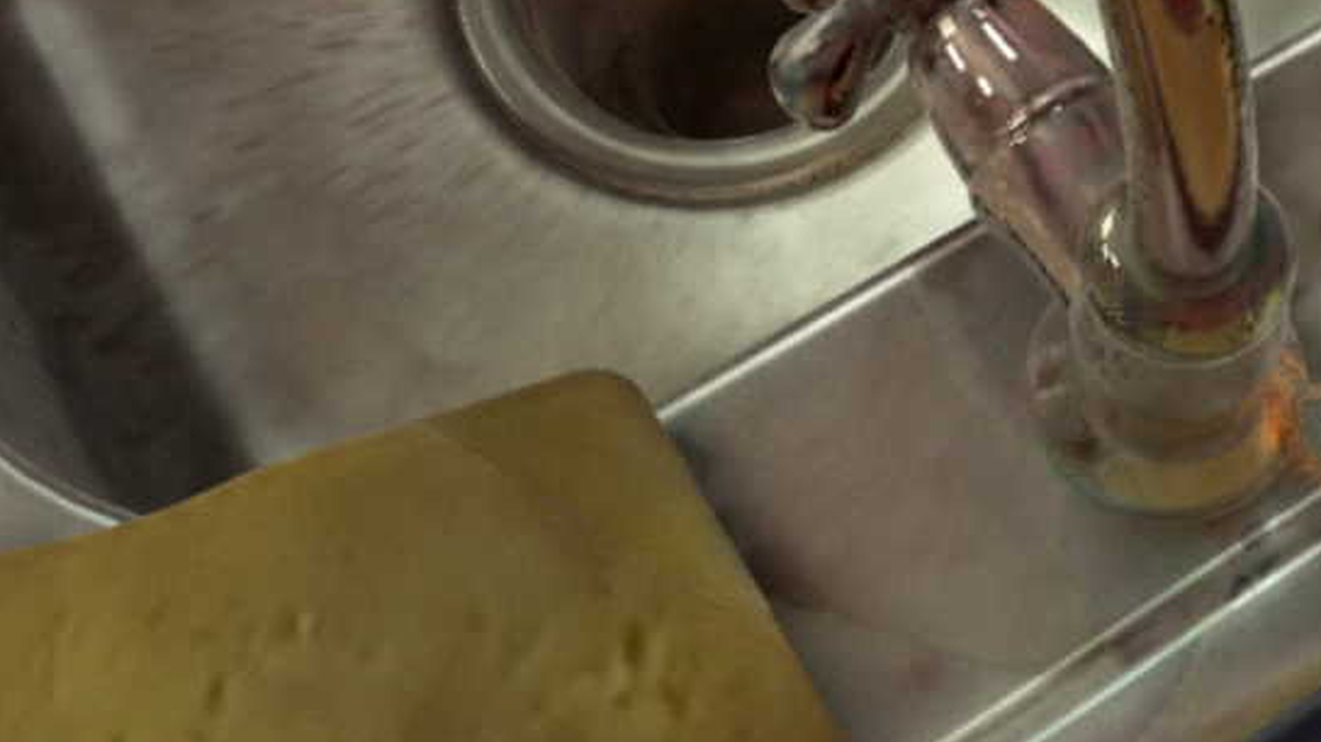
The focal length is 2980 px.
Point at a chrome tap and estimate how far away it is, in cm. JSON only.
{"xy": [1224, 363], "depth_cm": 40.7}
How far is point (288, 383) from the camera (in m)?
0.587
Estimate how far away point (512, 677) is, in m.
0.411
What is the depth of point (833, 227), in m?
0.602
